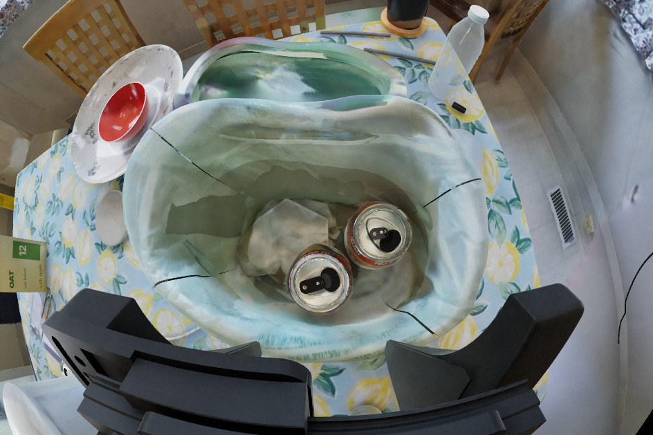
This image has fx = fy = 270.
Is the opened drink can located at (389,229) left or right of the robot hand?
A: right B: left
A
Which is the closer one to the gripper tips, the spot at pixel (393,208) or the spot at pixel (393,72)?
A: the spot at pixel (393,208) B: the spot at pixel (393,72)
A
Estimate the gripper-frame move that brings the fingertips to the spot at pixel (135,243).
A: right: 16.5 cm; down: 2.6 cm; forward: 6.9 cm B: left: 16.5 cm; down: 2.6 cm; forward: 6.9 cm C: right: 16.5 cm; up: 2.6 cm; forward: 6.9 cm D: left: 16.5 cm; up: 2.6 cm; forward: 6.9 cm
D
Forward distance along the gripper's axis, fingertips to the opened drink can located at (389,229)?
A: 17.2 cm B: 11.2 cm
B
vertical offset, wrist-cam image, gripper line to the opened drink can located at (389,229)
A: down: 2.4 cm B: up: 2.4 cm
B
